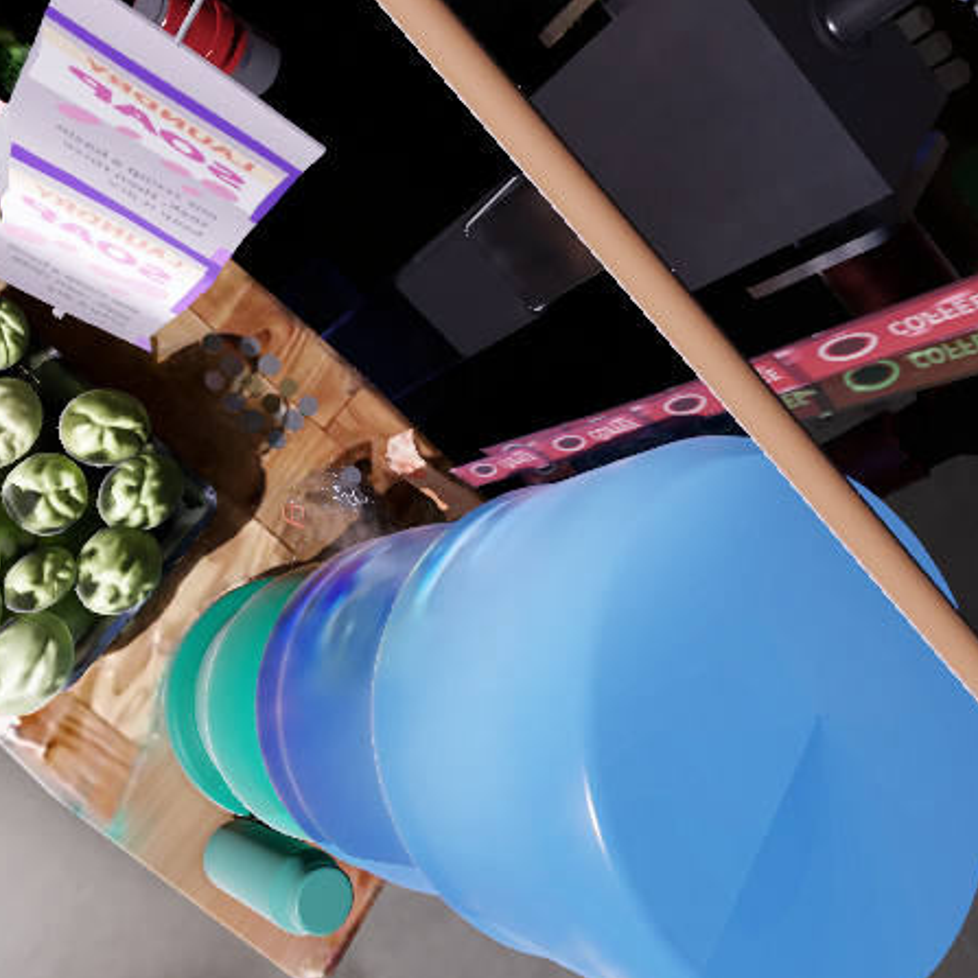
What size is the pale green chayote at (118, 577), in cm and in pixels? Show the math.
Actual span ~ 8.3 cm
Edge pixels: (118, 525), (118, 614)
Span in the image = 614 - 525 = 89 px
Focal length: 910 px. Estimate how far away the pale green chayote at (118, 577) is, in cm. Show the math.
Distance from the camera = focal length * actual span / span in the image = 910 * 8.3 / 89 = 84.9 cm
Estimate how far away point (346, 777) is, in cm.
53.9
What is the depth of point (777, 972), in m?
0.341
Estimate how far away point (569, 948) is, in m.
0.362
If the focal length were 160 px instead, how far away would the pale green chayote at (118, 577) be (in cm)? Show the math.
Distance from the camera = focal length * actual span / span in the image = 160 * 8.3 / 89 = 14.9 cm
